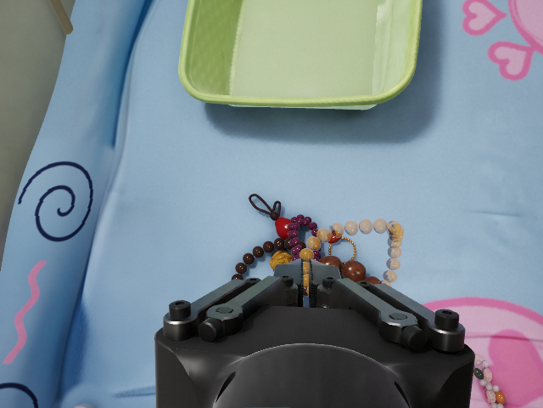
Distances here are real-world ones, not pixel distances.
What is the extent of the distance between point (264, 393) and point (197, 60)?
1.079 ft

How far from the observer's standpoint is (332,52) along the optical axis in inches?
15.16

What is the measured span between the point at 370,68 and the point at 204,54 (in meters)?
0.145

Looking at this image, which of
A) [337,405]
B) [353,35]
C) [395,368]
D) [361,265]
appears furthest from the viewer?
[353,35]

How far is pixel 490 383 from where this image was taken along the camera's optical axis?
0.297m

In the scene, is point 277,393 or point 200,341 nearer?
point 277,393

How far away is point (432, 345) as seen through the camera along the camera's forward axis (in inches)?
4.74

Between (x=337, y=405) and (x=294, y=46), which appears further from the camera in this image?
(x=294, y=46)

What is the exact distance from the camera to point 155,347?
0.408 feet

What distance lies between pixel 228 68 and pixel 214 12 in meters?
0.050

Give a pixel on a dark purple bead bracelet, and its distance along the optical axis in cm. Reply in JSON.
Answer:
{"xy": [299, 222], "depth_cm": 34.0}

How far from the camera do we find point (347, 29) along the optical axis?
1.274 ft

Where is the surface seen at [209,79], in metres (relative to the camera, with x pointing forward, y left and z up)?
(0.375, 0.054, 0.109)

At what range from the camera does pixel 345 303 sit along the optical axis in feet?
0.498

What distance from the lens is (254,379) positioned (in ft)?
0.294

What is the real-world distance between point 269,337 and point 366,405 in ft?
0.170

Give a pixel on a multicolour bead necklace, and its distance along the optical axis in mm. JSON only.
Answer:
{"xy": [501, 398], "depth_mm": 290}

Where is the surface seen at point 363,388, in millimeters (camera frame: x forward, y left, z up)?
(84, -18, -36)

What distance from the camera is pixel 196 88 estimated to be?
0.347 meters

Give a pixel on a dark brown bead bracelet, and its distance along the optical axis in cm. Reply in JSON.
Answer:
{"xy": [247, 258], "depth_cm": 34.3}

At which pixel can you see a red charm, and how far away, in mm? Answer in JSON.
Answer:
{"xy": [274, 216], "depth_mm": 348}
